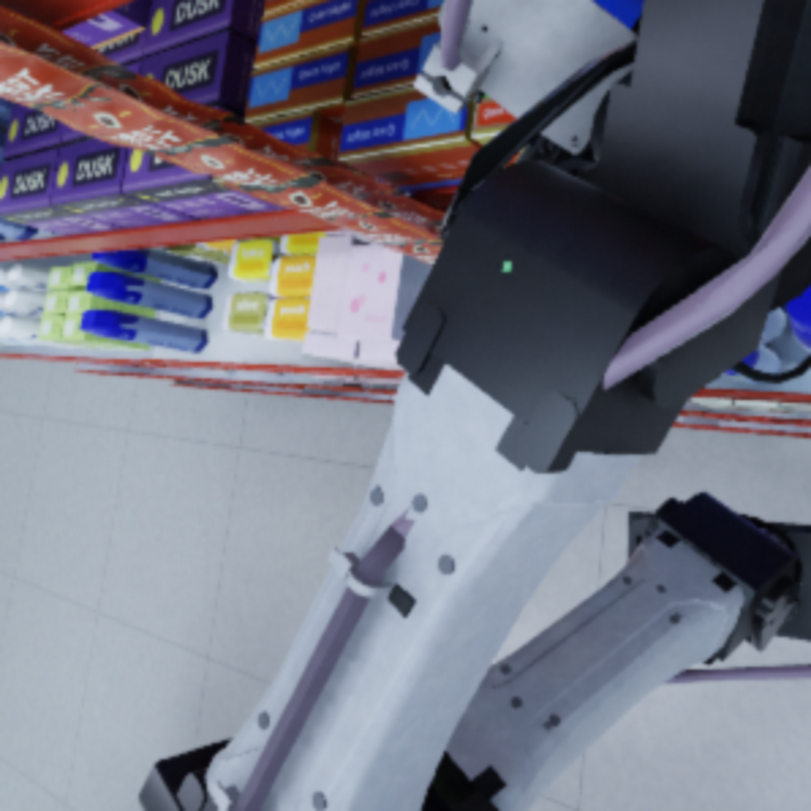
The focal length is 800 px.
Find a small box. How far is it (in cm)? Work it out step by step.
Pixel: (327, 295)
Opposite edges: (312, 329), (346, 234)
Apparent span = √((346 − 312)² + (329 − 234)²) = 101 px
Physical span ≈ 11.4 cm
Distance = focal length × physical span ÷ apparent span = 800 × 11.4 ÷ 101 = 90.3 cm
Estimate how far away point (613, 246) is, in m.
0.204
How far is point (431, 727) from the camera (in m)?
0.247
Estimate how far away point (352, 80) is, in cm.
57.2
